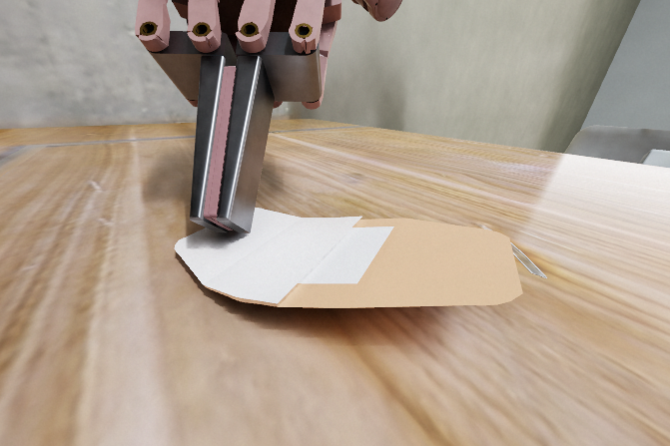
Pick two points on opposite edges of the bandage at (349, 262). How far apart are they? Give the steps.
Actual size ≈ 9.7 cm
Edges: (175, 250), (518, 275)
Size in the image = √((518 - 175)² + (275 - 250)²) = 344 px
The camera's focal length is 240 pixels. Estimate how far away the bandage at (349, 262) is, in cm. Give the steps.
Depth = focal length × actual size / size in the image = 240 × 9.7 / 344 = 6.8 cm
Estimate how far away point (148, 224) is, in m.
0.106
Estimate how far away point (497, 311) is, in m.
0.066
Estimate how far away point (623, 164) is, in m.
0.228
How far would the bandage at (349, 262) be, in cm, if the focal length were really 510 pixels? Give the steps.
Depth = focal length × actual size / size in the image = 510 × 9.7 / 344 = 14.4 cm
